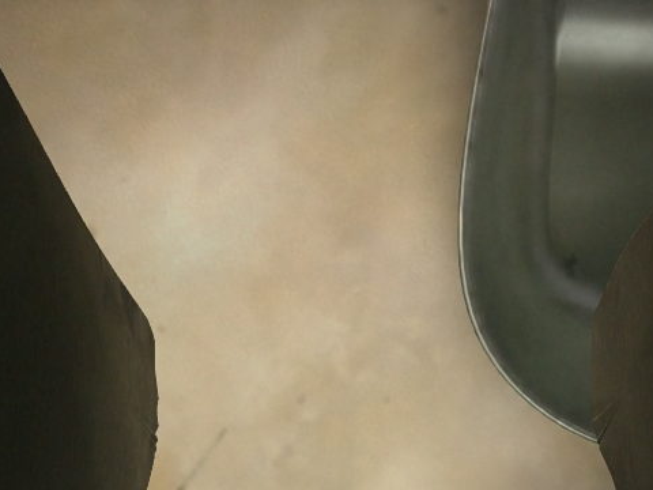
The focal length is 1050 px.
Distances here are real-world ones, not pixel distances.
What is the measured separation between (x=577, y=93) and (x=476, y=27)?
2.5 cm

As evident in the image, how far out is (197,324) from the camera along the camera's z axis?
0.238m

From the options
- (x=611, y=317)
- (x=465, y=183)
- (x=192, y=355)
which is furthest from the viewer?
(x=192, y=355)

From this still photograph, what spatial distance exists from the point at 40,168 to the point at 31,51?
0.172m

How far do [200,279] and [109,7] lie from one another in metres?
0.062

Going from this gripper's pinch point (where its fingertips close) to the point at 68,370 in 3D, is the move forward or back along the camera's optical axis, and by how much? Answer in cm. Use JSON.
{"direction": "back", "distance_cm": 3.1}

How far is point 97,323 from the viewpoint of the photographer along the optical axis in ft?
0.259

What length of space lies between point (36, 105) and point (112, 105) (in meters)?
0.017

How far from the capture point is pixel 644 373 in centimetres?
8.6

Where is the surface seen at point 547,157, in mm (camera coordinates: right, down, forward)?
(47, -19, 222)

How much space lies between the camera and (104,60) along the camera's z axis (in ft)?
0.738

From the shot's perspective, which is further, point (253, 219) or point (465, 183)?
point (253, 219)

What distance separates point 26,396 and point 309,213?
172mm

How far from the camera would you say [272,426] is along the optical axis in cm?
24.3

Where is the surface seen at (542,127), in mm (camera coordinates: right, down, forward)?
(45, -25, 220)

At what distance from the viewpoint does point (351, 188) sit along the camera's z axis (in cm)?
22.9

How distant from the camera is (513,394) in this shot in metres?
0.238

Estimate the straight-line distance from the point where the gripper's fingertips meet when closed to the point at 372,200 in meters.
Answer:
0.129

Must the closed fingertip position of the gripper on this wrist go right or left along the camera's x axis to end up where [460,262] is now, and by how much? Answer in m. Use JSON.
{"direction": "right", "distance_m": 0.019}

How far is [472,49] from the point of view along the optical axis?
220 mm

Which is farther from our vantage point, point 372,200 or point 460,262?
point 372,200

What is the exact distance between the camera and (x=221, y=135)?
22.7 cm

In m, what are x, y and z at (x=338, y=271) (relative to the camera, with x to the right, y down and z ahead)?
(0.003, 0.006, 0.233)

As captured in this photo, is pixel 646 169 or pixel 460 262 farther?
pixel 646 169

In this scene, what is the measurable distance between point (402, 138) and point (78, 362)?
16.0 cm

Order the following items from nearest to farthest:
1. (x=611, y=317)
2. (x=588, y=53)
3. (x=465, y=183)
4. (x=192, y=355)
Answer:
(x=611, y=317), (x=465, y=183), (x=588, y=53), (x=192, y=355)

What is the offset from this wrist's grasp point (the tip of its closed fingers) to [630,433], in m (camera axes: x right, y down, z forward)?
(0.022, 0.014, -0.010)
